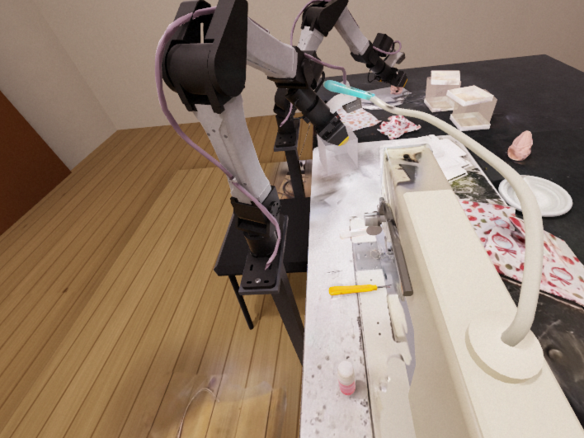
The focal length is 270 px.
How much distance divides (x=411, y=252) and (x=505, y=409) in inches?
6.26

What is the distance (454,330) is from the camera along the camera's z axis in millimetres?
226

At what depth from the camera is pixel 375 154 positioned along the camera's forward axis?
84.1cm

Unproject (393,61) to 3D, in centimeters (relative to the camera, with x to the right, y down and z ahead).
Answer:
(41.9, -65.2, 105.7)

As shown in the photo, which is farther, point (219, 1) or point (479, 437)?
point (219, 1)

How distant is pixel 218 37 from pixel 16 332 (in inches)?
73.88

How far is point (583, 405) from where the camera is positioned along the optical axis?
0.35 metres

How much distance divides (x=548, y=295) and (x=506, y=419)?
416 millimetres

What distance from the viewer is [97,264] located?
174.1cm

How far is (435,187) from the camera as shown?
359mm

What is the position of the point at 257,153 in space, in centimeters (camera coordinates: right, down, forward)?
(-27.9, -56.7, 234.6)

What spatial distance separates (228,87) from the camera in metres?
0.36

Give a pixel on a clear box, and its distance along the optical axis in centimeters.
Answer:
(468, 115), 85.5 centimeters

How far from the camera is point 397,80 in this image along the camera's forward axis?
107.5 cm

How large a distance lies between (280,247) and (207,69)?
379 millimetres

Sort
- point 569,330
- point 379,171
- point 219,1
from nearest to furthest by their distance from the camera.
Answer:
point 219,1 → point 569,330 → point 379,171

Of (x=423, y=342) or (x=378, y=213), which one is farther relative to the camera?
(x=378, y=213)

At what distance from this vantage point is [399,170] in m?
0.40
